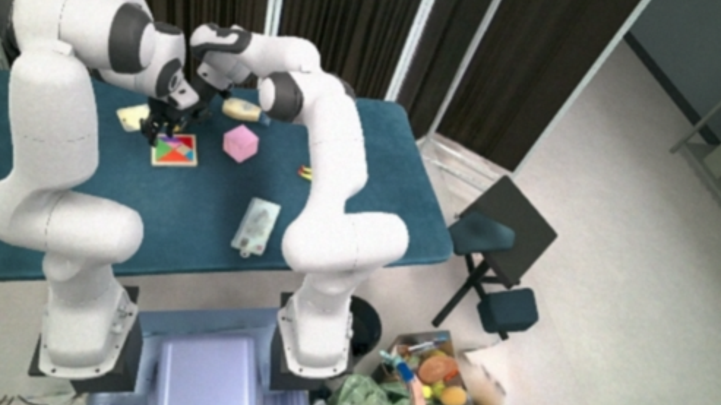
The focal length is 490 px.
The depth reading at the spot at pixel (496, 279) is 2.31 m.
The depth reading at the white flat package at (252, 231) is 1.33 m.
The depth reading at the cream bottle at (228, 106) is 1.56 m.
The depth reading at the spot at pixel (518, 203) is 2.11 m.
